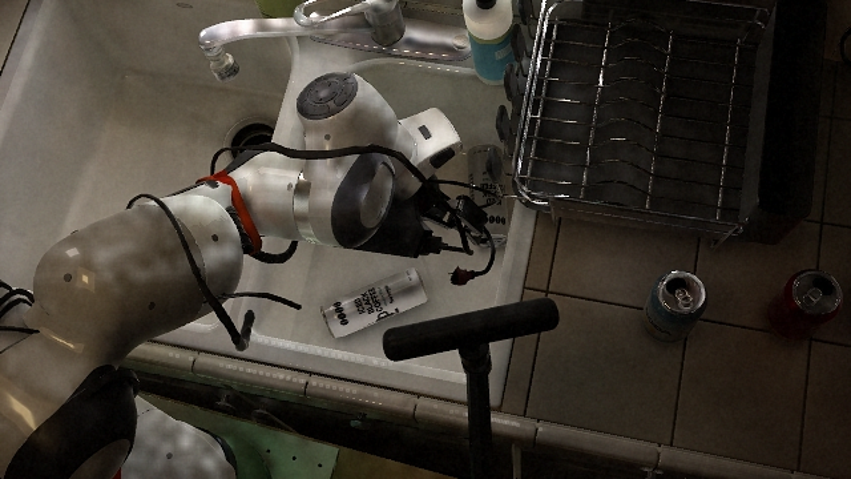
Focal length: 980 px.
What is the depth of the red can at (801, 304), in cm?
112.3
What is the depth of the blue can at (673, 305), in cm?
112.3
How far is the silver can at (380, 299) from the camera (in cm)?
144.7
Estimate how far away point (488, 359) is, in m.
1.045
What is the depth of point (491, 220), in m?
1.482
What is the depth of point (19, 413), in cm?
71.7
